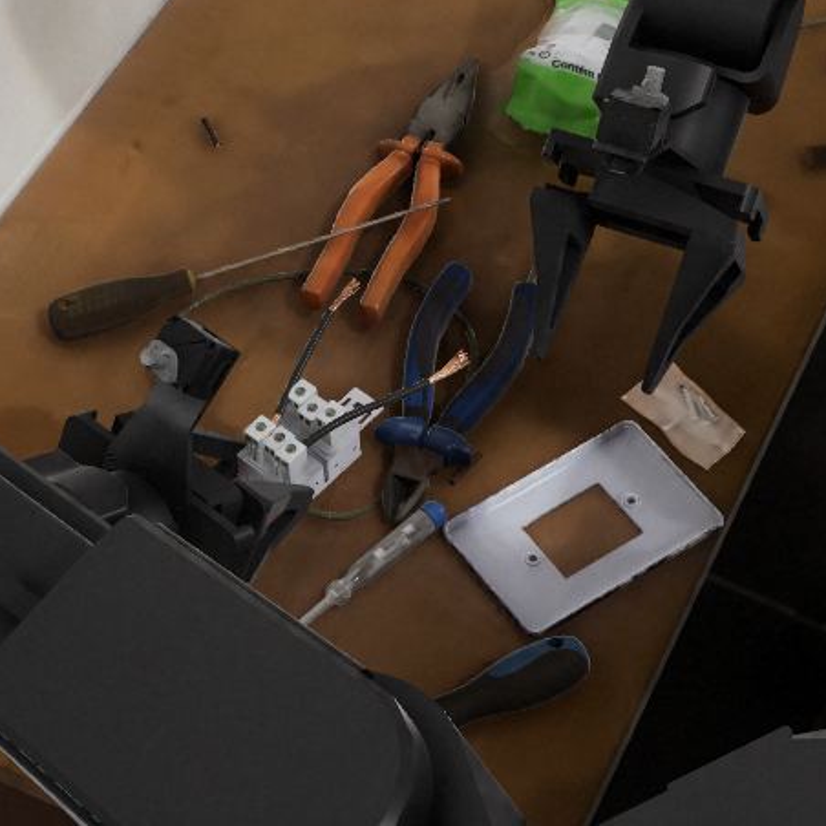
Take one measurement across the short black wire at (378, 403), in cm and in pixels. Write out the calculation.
Physical size ≈ 8.7 cm
Opposite edges: (303, 444), (467, 356)
Size in the image = sqrt((467 - 303)^2 + (444 - 356)^2) = 186 px
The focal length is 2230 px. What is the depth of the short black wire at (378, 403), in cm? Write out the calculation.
Distance = focal length * physical size / size in the image = 2230 * 8.7 / 186 = 104.3 cm
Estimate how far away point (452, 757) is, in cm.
62.8
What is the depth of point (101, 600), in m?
0.696
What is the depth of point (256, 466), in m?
1.025
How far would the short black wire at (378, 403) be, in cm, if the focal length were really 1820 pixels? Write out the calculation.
Distance = focal length * physical size / size in the image = 1820 * 8.7 / 186 = 85.1 cm
